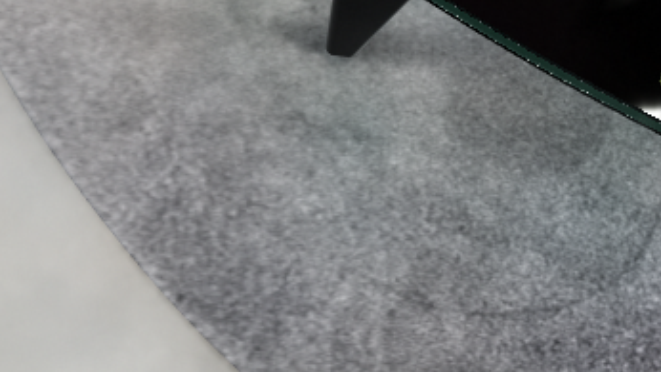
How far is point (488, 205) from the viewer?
76.3 cm

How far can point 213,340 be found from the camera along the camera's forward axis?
66.5 cm

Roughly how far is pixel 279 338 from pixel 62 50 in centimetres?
51.9

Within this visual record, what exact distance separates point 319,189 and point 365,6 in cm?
24.7

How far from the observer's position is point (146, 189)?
0.685 m

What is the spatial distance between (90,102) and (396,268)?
491 mm

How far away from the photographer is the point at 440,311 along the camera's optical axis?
72.3cm

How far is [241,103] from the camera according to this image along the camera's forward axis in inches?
28.79

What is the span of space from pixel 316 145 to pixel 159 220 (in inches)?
9.63

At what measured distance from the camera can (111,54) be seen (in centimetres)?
71.3

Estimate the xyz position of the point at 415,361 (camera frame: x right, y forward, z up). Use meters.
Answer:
(0.107, 0.705, -0.232)

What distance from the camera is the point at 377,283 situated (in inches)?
28.19

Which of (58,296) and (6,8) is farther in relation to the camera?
(6,8)

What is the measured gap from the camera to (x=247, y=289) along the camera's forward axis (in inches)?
26.95

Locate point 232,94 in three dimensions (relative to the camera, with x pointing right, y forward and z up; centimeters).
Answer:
(-14.5, 73.2, 13.3)

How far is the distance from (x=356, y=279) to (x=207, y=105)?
0.322 metres

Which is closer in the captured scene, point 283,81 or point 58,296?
point 58,296

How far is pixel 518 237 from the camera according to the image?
76.1cm

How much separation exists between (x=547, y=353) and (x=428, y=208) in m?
0.241

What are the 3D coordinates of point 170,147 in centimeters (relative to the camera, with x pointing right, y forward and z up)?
(-22.8, 70.2, 5.4)
